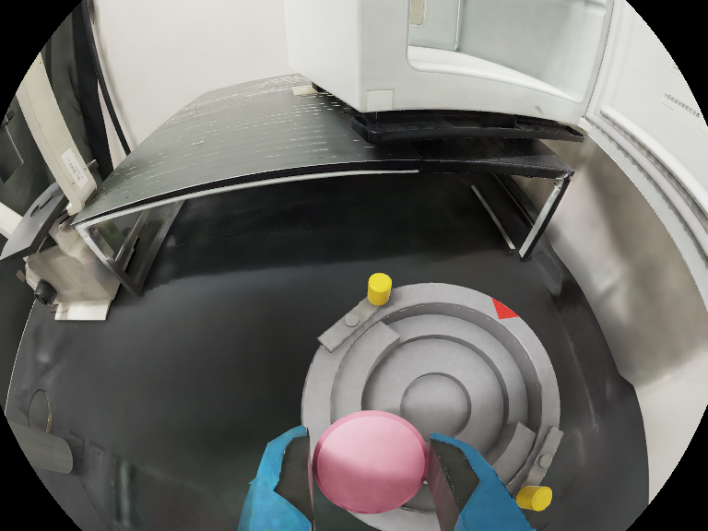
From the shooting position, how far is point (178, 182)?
19.6 centimetres

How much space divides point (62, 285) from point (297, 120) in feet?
1.52

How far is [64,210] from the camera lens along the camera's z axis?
178 mm

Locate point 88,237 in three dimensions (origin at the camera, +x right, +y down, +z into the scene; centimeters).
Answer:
(-31.7, -3.4, 19.7)

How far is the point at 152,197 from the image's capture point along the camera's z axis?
0.610 ft

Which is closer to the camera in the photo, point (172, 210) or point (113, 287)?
point (113, 287)

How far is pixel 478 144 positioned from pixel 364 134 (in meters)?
0.14

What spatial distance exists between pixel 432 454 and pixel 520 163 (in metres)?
0.25

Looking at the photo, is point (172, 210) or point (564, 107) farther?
point (172, 210)

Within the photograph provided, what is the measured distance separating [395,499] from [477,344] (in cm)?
15.9

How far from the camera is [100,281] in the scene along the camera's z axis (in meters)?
0.26

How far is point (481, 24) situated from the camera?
264mm

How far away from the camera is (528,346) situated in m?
0.19

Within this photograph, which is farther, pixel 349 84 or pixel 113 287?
pixel 113 287

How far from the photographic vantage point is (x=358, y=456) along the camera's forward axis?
4.32 inches

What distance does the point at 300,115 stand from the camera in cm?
28.1

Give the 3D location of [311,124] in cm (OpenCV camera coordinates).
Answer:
(-4.7, -15.4, 25.6)
